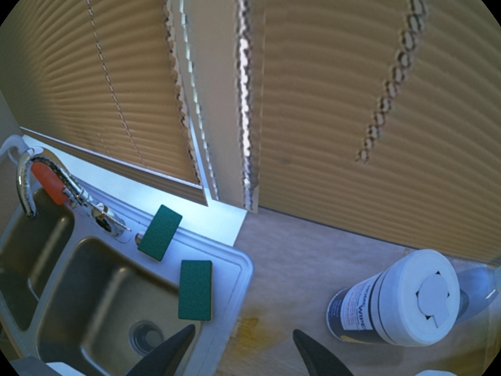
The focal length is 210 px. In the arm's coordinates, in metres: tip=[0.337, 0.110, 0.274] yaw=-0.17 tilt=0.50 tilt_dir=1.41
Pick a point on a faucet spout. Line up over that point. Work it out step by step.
Faucet spout: pixel (32, 158)
Going straight down, the gripper lands at: (247, 325)
Offset right in the picture ≈ -0.388 m
Offset up in the picture ≈ 0.182 m
Picture right, in the arm's axes = (cos(yaw), sin(yaw)) = (cos(-0.17), sin(-0.17)) = (0.986, -0.169)
Picture up, in the arm's axes = (-sin(yaw), cos(yaw)) = (0.169, 0.986)
Move = offset right · picture right + offset up · picture up = -0.388 · (0.986, -0.169) + 0.182 · (0.169, 0.986) = (-0.352, 0.245) m
Target = tip + move = (0.337, 0.110) + (-0.352, 0.245) = (-0.015, 0.355) m
Length of the move = √((-0.352)² + 0.245²) = 0.429 m
Lined up already (within 0.02 m)? 0.429 ≥ 0.02, so no
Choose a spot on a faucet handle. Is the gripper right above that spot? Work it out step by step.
Faucet handle: pixel (102, 216)
Going straight down, the gripper lands at: (247, 325)
Offset right in the picture ≈ -0.279 m
Offset up in the picture ≈ 0.158 m
Picture right, in the arm's axes = (cos(yaw), sin(yaw)) = (cos(-0.17), sin(-0.17)) = (0.986, -0.169)
Picture up, in the arm's axes = (-sin(yaw), cos(yaw)) = (0.169, 0.986)
Move = offset right · picture right + offset up · picture up = -0.279 · (0.986, -0.169) + 0.158 · (0.169, 0.986) = (-0.248, 0.203) m
Target = tip + move = (0.337, 0.110) + (-0.248, 0.203) = (0.089, 0.313) m
Length of the move = √((-0.248)² + 0.203²) = 0.320 m
Lined up (within 0.02 m)? 0.320 ≥ 0.02, so no
